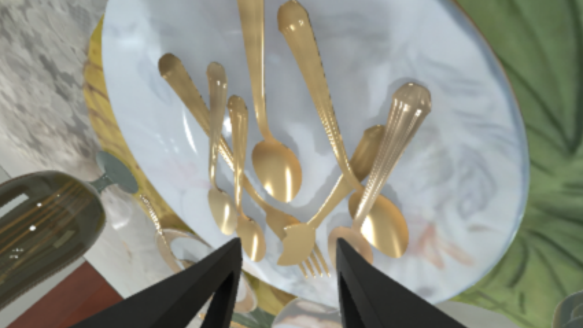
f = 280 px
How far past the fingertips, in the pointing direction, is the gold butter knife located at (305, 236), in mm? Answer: 63 mm
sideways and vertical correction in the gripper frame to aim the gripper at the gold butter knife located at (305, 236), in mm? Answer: right 7 mm, then down 40 mm
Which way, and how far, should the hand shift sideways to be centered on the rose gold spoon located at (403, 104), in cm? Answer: right 4.9 cm
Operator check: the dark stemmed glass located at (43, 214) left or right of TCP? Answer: left
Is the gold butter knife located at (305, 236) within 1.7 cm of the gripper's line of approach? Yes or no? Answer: no
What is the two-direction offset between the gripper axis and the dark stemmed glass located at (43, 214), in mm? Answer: left 203 mm, then down 37 mm
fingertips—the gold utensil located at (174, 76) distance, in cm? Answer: 12.5 cm
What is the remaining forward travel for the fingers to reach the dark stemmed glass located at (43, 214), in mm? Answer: 88 mm
